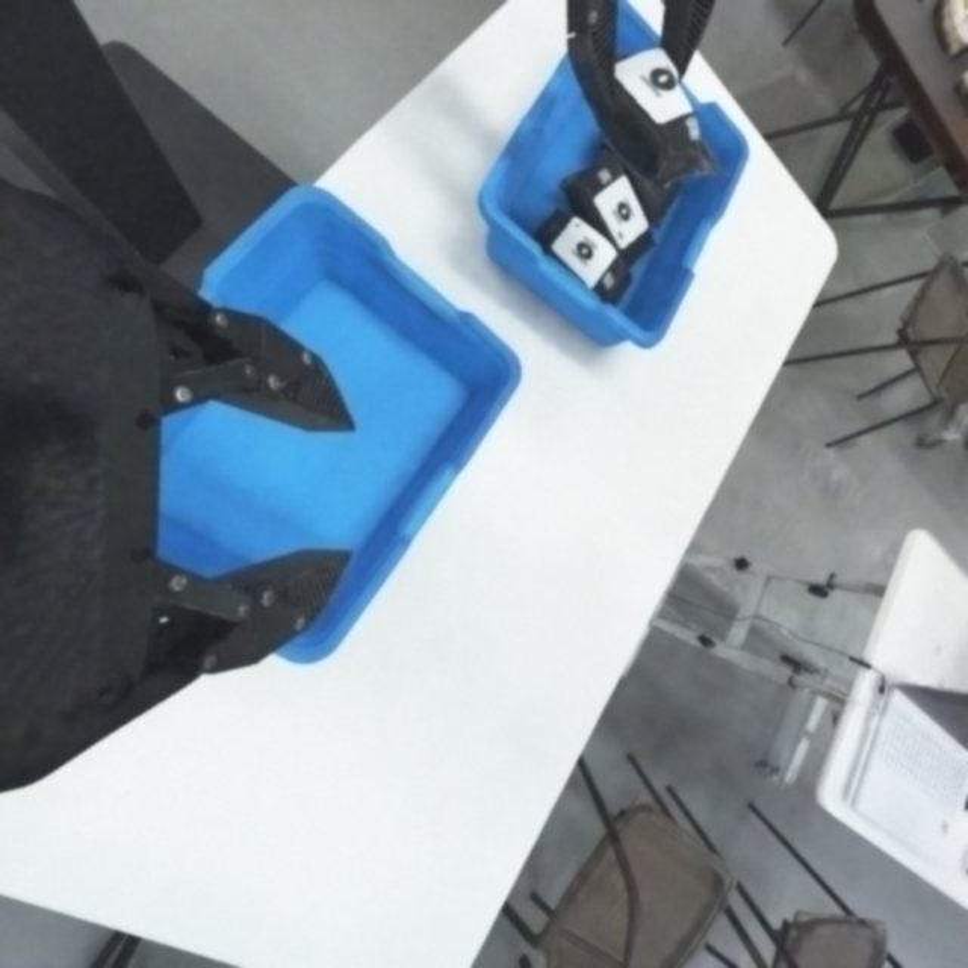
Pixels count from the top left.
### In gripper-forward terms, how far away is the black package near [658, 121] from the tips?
about 7.6 cm

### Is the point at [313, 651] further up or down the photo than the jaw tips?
down

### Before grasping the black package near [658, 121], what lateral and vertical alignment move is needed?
right 20.2 cm; up 27.0 cm

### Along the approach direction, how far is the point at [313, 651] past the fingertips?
about 8.2 cm

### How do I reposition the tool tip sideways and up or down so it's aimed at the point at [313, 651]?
left 5.7 cm; down 12.2 cm

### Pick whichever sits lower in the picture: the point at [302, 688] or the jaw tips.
the point at [302, 688]

